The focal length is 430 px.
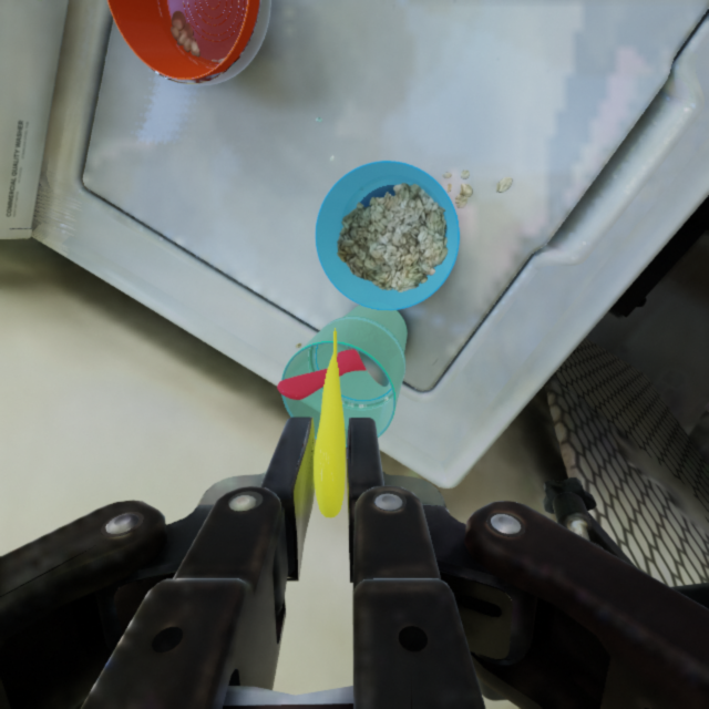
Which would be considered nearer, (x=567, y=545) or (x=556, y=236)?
(x=567, y=545)

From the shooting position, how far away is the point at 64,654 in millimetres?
69

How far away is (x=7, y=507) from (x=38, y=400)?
4.55 inches

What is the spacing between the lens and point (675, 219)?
344 millimetres

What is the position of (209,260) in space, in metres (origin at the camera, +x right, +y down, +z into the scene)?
(-0.152, -0.098, 0.457)

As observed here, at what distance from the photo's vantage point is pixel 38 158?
44.7cm

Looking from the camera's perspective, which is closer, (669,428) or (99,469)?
(99,469)

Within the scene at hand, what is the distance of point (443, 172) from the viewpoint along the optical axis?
367 millimetres

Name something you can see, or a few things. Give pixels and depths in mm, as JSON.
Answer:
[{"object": "blue bowl", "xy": [358, 186], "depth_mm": 377}, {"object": "oats", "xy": [415, 270], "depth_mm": 385}]

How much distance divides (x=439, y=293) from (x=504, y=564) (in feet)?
1.18

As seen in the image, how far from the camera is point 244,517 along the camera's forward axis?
0.07 meters

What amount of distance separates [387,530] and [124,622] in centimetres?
4.3

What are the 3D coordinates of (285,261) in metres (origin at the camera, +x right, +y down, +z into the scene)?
(-0.069, -0.092, 0.433)

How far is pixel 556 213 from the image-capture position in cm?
36.3

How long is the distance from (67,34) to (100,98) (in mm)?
54

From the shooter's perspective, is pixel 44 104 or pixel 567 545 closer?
pixel 567 545

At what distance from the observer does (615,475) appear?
66.1cm

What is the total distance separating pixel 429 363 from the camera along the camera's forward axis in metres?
0.44
